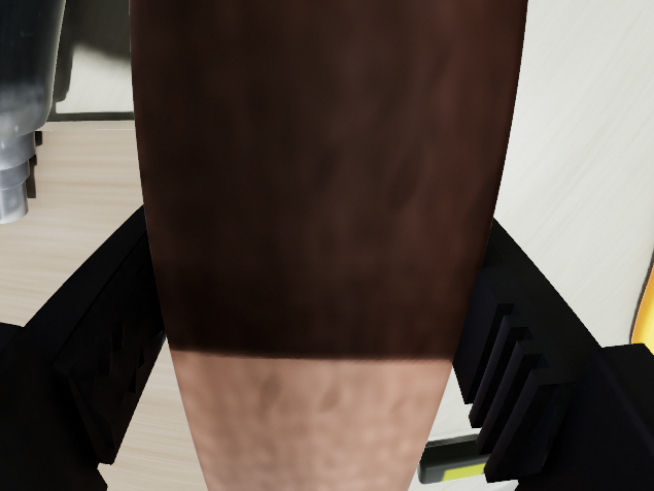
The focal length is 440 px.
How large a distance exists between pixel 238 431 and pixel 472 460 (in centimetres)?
24.9

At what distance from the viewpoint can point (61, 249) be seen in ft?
0.597

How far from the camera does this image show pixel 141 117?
0.134 ft

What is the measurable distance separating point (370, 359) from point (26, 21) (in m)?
0.148

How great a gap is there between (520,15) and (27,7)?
0.488 ft

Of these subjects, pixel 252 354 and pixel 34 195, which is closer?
pixel 252 354

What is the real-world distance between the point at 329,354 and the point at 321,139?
0.028 metres

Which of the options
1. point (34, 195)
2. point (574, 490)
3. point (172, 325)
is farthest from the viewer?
point (34, 195)

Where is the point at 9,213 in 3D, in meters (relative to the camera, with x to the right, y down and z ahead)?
(-0.133, -0.012, 0.150)

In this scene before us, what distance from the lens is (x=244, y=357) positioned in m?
0.057

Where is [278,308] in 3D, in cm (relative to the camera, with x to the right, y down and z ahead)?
(-0.6, 0.8, 5.3)

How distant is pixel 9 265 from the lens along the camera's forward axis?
0.187 m

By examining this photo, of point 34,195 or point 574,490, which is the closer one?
point 574,490

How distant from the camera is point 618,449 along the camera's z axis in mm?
25

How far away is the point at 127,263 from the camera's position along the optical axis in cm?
4.9

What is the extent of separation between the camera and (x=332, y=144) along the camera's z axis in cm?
4.3

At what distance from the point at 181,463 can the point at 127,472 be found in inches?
2.26

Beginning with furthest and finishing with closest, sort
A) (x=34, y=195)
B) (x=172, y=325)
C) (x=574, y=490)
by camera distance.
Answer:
(x=34, y=195) > (x=172, y=325) > (x=574, y=490)

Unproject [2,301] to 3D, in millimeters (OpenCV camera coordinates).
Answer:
(-184, 34, 199)

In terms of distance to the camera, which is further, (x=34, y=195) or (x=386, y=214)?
(x=34, y=195)

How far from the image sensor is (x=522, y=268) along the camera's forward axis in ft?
0.165

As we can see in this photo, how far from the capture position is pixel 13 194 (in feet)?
0.486
